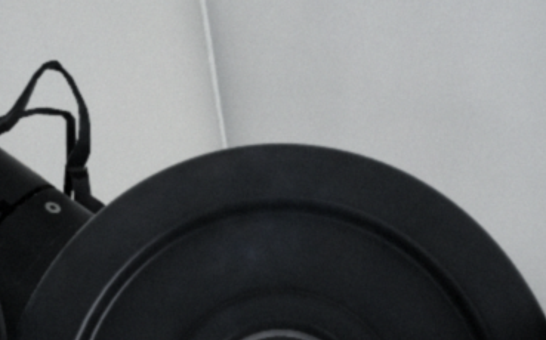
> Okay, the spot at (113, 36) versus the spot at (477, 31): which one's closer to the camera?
That would be the spot at (477, 31).
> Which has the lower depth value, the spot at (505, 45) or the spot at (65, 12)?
Looks like the spot at (505, 45).
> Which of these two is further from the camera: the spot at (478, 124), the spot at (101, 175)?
Probably the spot at (101, 175).
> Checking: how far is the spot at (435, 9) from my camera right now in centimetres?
Depth: 63.9 cm.
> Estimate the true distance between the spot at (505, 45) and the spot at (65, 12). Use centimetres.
Roughly 47.0 cm in a straight line.
